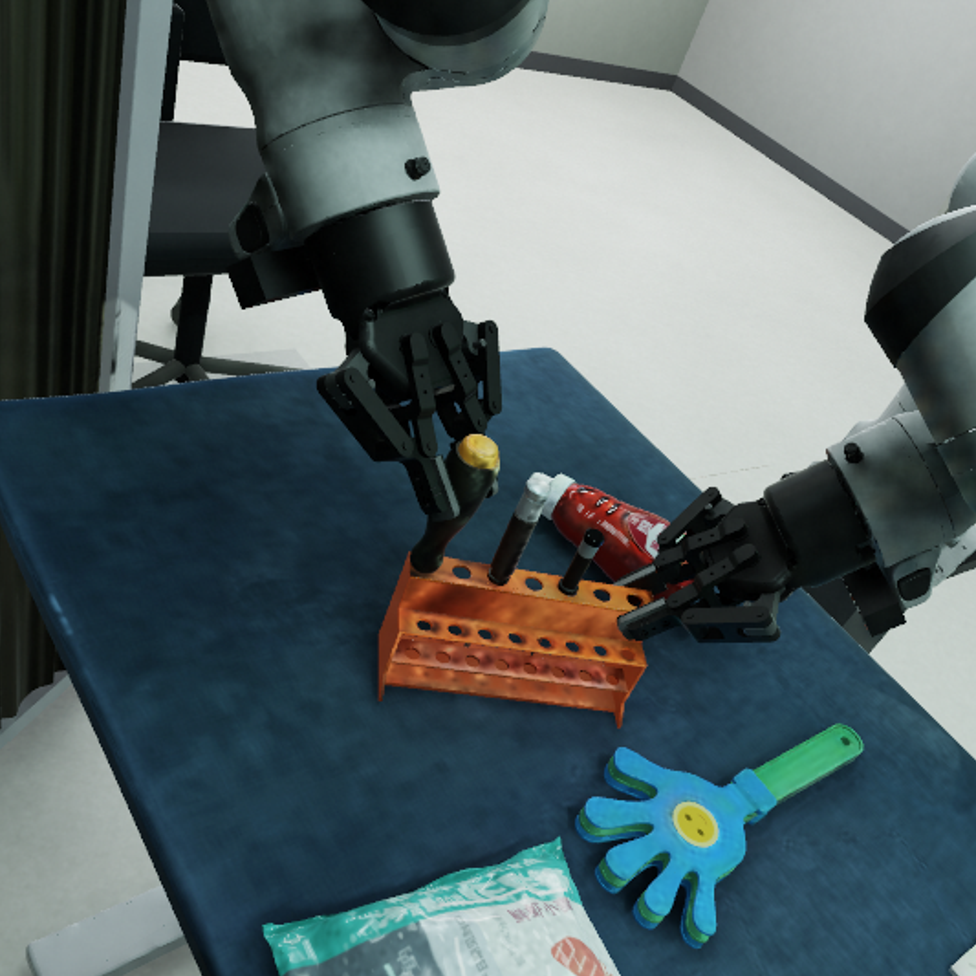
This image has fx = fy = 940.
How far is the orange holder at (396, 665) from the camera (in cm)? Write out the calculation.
Actual size ≈ 18.3 cm
Edge pixels: (382, 624), (644, 655)
Apparent size = √((644 - 382)² + (655 - 624)²) = 264 px
Distance = focal length × actual size / apparent size = 940 × 18.3 / 264 = 65.2 cm
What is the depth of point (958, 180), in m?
0.84
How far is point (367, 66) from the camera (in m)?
0.48
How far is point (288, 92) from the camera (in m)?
0.48
